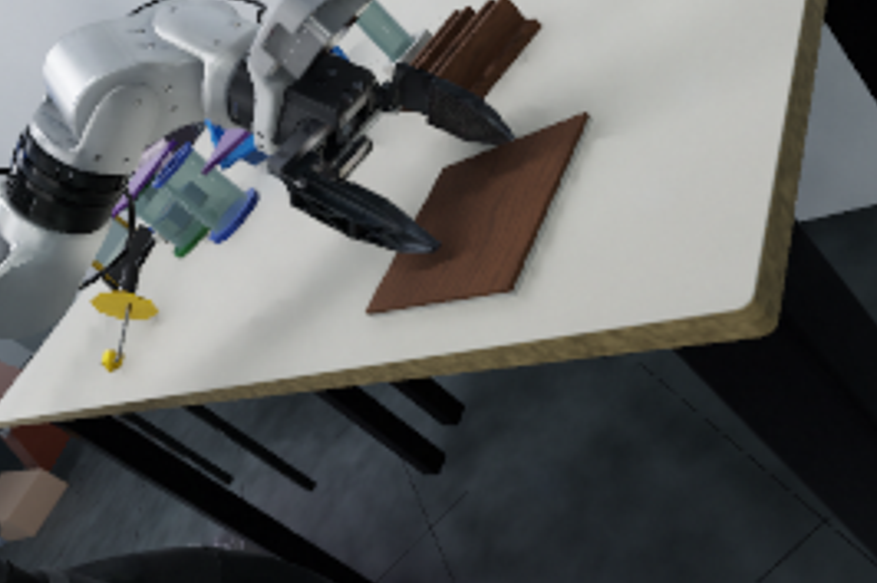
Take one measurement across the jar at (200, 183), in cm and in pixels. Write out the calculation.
True size ≈ 9.0 cm
Endpoints: (173, 158), (242, 223)
Size in the image = √((242 − 173)² + (223 − 158)²) = 95 px
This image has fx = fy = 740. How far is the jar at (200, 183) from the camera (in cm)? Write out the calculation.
Distance from the camera = focal length × true size / size in the image = 740 × 9.0 / 95 = 70.1 cm
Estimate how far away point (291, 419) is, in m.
2.115
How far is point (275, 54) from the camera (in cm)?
34.5
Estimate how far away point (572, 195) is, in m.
0.320
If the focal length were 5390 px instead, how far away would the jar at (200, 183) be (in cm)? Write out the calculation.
Distance from the camera = focal length × true size / size in the image = 5390 × 9.0 / 95 = 510.6 cm
